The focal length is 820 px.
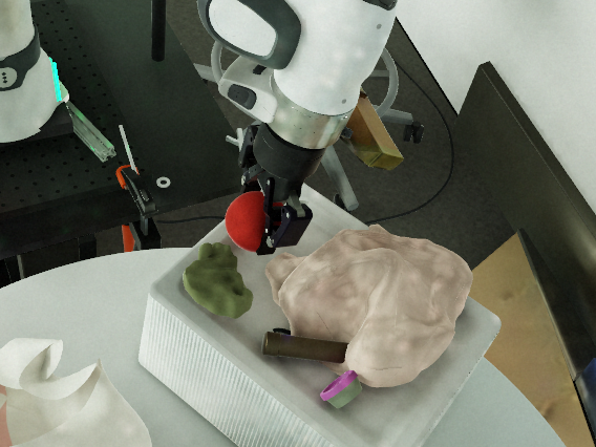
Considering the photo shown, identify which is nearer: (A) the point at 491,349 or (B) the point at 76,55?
(B) the point at 76,55

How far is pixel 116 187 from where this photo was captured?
1.220 m

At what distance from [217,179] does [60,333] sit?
346 mm

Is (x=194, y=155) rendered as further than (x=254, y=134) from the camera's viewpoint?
Yes

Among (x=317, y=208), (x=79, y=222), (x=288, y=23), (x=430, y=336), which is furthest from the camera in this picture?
(x=79, y=222)

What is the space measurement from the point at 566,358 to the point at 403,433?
128.3cm

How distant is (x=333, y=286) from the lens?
90.0 centimetres

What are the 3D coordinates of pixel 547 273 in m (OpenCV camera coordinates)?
(0.657, 0.131, 2.150)

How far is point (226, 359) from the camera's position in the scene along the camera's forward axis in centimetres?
89.1

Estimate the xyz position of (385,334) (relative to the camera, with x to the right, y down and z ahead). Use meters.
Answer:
(0.091, 0.114, 0.846)

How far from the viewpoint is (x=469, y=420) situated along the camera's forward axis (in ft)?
3.498

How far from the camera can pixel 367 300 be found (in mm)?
901

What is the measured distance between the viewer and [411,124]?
2399mm

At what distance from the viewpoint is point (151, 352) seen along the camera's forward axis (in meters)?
1.005

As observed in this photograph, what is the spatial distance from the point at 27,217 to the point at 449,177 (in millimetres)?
1460

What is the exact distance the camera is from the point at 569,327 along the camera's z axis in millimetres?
2042

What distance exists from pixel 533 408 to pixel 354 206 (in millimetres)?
1112
